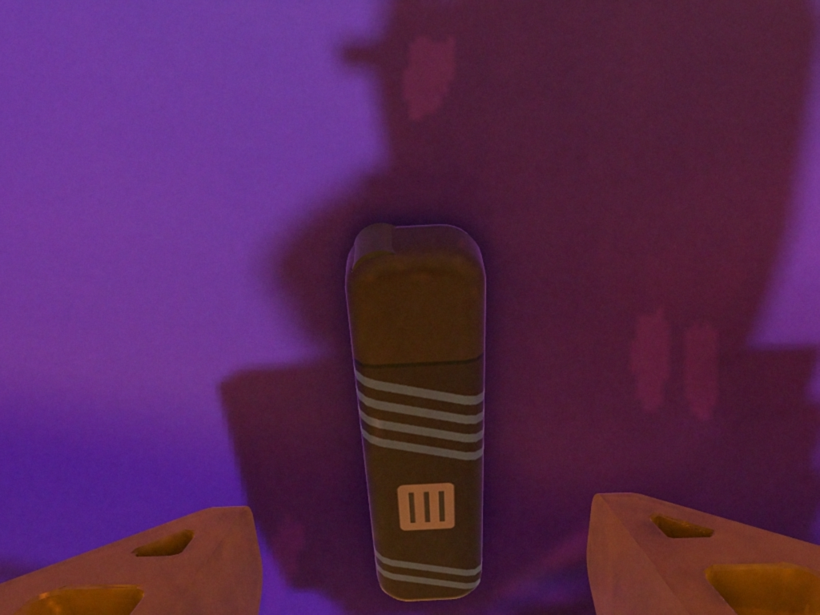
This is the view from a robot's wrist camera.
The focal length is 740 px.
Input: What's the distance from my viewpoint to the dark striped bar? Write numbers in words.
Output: One hundred ten millimetres
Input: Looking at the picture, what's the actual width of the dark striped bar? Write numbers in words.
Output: Twenty-one millimetres
